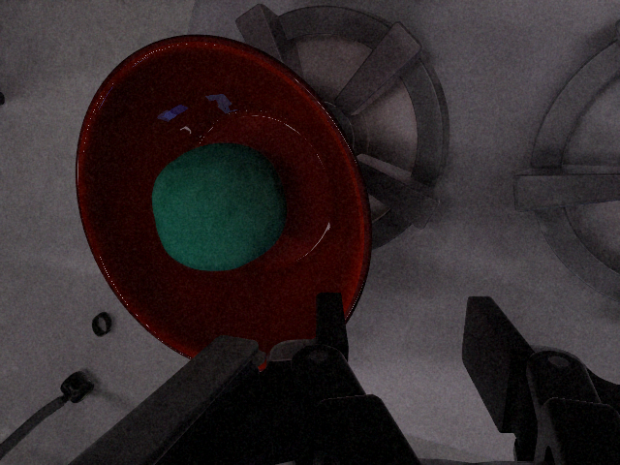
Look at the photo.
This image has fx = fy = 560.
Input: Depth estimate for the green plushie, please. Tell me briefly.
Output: Maybe 9.8 in.
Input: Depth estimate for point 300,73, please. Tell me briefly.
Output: Maybe 11.3 in.
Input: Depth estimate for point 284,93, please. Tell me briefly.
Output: Maybe 10.2 in.
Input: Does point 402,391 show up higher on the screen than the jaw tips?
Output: No.
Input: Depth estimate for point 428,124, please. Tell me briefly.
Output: Maybe 10.5 in.
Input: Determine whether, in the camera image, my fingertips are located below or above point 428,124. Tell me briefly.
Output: The fingertips appear below point 428,124 in the camera image.
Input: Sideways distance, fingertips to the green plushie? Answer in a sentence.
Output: That's 3.1 in left.
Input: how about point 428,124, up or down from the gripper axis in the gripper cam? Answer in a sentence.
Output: Shift up, then it points at point 428,124.
